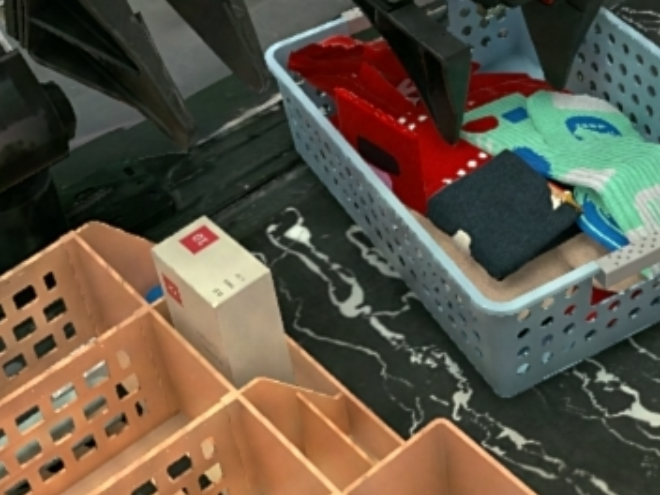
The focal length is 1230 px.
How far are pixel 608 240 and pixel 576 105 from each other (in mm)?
142

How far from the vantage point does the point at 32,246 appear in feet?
2.588

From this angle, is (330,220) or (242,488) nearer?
(242,488)

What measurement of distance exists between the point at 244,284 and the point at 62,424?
160 mm

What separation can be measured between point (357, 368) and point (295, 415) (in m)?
0.089

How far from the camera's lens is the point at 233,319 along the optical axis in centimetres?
60.1

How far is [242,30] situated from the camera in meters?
0.485

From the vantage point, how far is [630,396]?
68.7 cm

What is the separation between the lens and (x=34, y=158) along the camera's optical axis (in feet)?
2.397

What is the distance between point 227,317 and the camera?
0.598 m

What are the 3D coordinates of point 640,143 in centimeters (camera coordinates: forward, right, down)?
(75.3, 19.0, -6.4)

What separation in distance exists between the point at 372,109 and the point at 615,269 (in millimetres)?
172

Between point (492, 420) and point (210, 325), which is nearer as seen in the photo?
point (210, 325)

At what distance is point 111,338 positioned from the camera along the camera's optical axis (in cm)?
64.6

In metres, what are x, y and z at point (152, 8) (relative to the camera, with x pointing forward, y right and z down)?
(1.042, -0.151, -0.204)

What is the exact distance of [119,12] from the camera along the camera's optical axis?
1.478ft

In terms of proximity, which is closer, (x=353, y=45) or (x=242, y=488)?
(x=242, y=488)
